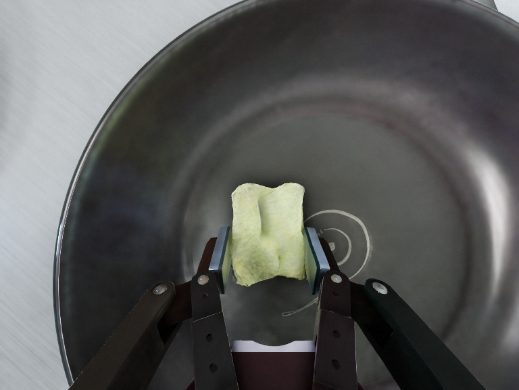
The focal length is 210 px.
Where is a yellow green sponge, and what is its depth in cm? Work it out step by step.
Location: (269, 250)
Endpoints: (266, 186), (267, 278)
Size in pixels = √((267 - 266)² + (278 - 186)²) = 92 px
Real size ≈ 6.0 cm
Distance from the camera = focal length · real size / size in pixels = 210 · 6.0 / 92 = 13.7 cm
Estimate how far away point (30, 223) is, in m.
0.17
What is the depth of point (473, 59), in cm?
13.0
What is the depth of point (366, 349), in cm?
15.6
